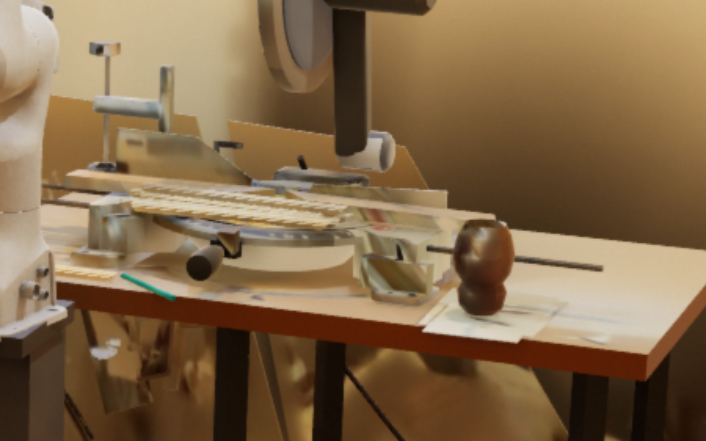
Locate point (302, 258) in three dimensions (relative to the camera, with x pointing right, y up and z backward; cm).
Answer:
(-7.1, -5.3, -359.2)

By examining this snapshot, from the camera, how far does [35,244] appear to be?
3.252 metres

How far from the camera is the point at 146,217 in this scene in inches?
143.67

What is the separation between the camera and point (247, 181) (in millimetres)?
3710

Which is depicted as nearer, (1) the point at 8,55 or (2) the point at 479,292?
(1) the point at 8,55

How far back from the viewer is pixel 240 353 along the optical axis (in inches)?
140.51

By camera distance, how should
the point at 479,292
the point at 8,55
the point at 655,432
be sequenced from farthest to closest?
the point at 655,432, the point at 479,292, the point at 8,55

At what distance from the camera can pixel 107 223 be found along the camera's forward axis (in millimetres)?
3649

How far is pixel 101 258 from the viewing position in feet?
11.887

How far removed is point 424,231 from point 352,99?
319 millimetres

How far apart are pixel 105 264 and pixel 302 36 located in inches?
16.72

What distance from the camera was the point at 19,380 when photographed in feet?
10.622

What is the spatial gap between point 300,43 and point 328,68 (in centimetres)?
15.9

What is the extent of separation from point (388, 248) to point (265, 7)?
374mm

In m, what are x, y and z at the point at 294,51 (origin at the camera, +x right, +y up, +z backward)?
(-0.083, 0.238, -3.625)

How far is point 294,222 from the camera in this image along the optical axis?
355.4 centimetres
